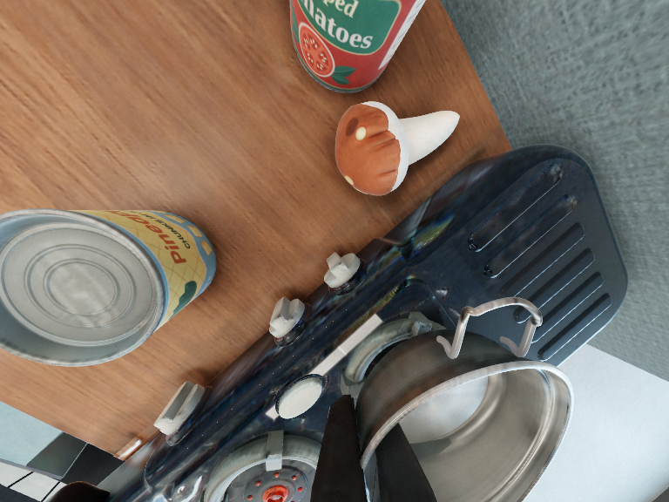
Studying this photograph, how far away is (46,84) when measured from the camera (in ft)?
0.344

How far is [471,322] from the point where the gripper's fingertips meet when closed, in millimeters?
93

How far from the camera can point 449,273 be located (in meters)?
0.119

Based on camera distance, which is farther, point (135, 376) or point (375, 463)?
point (135, 376)

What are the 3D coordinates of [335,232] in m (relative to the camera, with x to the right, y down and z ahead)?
(0.001, -0.014, 0.147)

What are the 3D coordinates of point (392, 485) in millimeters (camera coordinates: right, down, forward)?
(18, 74, 61)

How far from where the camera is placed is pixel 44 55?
10.2cm

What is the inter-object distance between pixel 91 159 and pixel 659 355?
488 millimetres

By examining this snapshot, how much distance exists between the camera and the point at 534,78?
12.5cm

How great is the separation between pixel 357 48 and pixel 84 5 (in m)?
0.145

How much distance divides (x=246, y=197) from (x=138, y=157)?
0.064 metres

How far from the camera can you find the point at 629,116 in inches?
4.18

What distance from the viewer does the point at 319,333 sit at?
0.372ft

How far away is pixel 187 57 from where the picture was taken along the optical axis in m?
0.112

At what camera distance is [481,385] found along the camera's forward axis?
111 millimetres

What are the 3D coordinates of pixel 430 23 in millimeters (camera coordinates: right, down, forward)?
(65, -153, 130)

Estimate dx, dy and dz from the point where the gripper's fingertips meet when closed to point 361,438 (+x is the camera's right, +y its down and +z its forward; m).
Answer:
(-0.001, -0.003, -0.015)

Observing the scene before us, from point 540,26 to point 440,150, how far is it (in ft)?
0.236

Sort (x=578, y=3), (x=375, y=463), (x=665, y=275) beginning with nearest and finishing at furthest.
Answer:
(x=375, y=463) < (x=578, y=3) < (x=665, y=275)

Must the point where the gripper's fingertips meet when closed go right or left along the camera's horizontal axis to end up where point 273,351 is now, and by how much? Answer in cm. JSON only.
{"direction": "left", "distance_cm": 5.0}

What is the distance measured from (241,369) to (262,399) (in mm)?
25

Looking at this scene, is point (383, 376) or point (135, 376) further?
point (135, 376)

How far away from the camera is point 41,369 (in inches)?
5.20

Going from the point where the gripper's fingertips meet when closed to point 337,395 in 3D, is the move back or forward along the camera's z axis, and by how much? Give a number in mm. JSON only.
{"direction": "forward", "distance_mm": 25}

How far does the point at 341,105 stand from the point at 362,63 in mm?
30

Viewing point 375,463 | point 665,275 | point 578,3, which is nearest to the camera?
point 375,463
